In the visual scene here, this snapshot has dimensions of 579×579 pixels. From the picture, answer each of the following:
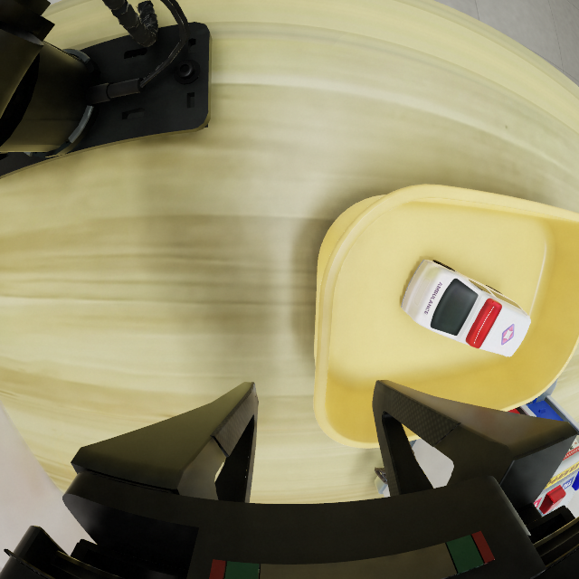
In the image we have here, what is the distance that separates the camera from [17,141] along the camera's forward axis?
0.084 meters

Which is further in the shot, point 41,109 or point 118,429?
point 118,429

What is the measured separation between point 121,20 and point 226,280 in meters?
0.155

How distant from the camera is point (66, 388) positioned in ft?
0.675

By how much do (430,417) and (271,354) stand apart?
152 mm

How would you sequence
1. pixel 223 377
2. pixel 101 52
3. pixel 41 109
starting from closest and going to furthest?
pixel 41 109
pixel 101 52
pixel 223 377

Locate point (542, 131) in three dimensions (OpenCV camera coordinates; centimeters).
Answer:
(21.5, -13.4, 15.9)

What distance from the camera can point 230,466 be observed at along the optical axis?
0.277 feet

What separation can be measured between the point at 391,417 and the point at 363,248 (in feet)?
0.367

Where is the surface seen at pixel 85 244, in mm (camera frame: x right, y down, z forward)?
(-137, -30, 164)

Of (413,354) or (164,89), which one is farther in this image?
(413,354)

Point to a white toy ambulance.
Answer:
[433,293]

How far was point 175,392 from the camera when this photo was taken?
0.214 metres

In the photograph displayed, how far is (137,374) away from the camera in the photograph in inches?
8.08

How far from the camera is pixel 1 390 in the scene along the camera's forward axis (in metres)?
0.202

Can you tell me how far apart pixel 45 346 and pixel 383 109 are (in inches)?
12.30

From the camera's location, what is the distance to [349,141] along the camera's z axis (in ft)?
0.521

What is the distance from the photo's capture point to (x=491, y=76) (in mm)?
142
